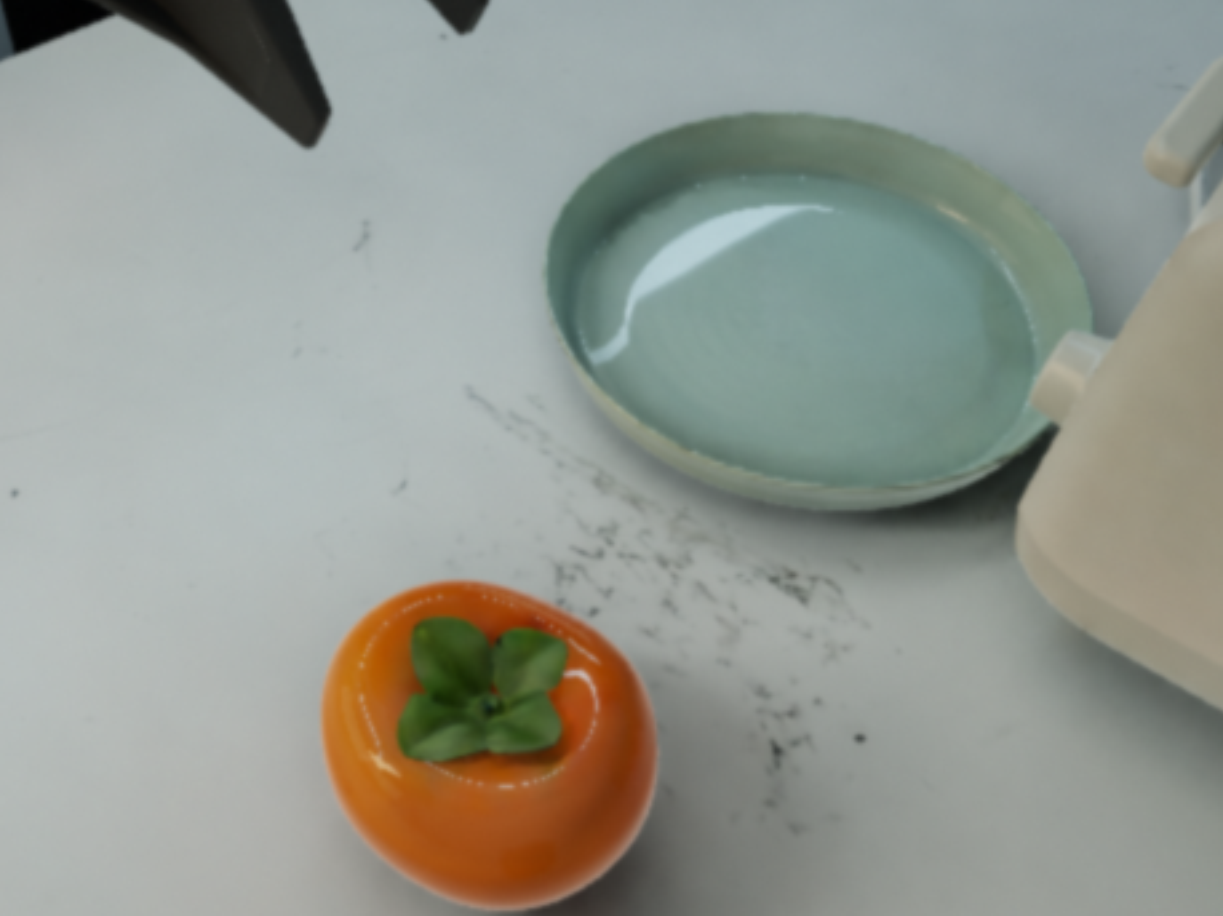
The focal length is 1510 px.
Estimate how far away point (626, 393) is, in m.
0.50
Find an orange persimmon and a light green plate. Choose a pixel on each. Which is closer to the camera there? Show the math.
Orange persimmon: at (484, 719), depth ≈ 37.0 cm
Light green plate: at (847, 263), depth ≈ 53.9 cm
Compare the depths: 37.0 < 53.9
Answer: orange persimmon
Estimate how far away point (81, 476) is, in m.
0.49
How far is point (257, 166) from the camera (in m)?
0.59
